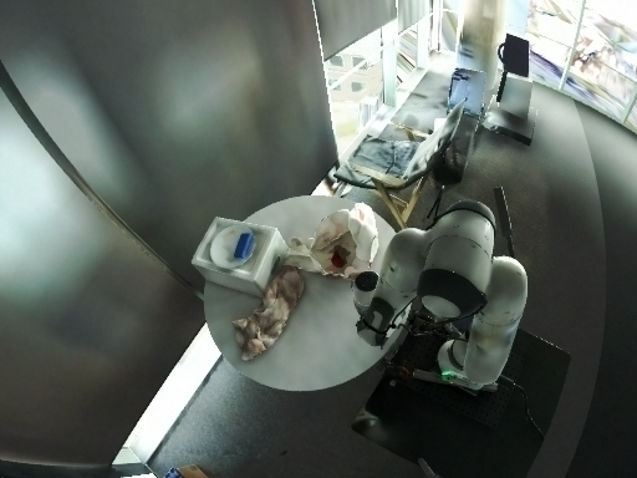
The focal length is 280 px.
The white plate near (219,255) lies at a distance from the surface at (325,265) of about forty-nine centimetres.
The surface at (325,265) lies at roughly one hundred twenty-eight centimetres from the camera.
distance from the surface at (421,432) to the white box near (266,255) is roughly ninety-four centimetres
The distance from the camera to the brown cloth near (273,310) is one hundred fifteen centimetres.
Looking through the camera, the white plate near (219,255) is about one hundred twenty-one centimetres away.
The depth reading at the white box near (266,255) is one hundred eighteen centimetres.
